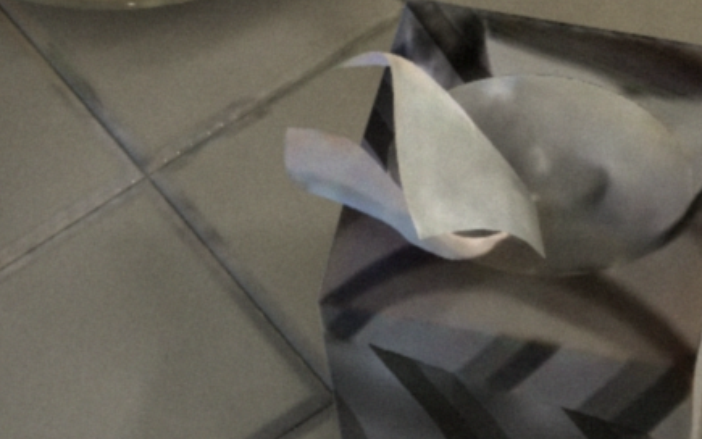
Between the spot at pixel (657,68) and the striped tissue box at (444,376), how far is it? (in cm) Roughly is fine.
around 11 cm
Tell me the distance between the spot at pixel (16,302) and the spot at pixel (623,54). (in cm) Roughly is fine.
around 24 cm
As seen in the photo, which lies farther from the camera: the spot at pixel (452,236) or the spot at pixel (16,302)?
the spot at pixel (16,302)
